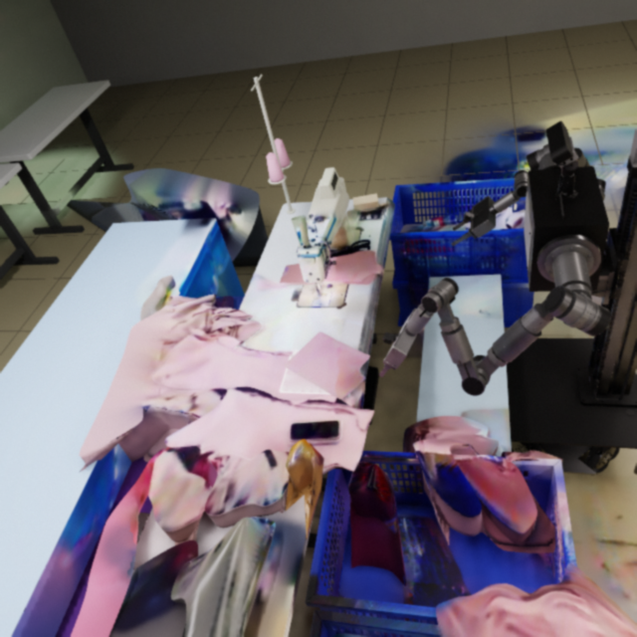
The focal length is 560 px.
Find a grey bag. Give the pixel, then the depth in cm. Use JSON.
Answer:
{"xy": [209, 603], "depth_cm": 130.7}

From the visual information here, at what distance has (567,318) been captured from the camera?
134.0cm

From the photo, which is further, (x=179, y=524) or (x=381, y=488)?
(x=381, y=488)

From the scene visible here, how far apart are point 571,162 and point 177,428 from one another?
1.440 m

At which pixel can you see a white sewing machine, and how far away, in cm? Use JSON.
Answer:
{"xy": [322, 239], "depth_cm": 201.5}

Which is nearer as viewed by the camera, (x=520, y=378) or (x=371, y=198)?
(x=520, y=378)

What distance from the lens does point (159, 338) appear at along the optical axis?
6.655ft

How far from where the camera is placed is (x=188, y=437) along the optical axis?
173.7 centimetres

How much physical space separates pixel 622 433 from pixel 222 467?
4.440ft

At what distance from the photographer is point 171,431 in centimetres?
191.3

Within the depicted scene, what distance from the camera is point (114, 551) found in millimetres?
1445

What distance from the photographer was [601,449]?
206.3cm

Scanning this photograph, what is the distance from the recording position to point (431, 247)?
8.432ft

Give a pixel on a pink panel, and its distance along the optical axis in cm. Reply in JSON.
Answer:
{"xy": [329, 355], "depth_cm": 188.8}

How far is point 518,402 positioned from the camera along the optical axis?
2096 mm

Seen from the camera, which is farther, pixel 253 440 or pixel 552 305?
pixel 253 440

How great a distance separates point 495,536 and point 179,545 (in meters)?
0.897

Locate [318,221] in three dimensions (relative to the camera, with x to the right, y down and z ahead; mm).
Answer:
(-2, -359, 2085)

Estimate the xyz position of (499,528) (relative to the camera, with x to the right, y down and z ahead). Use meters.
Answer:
(0.524, 0.608, 1.635)

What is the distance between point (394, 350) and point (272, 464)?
0.462m
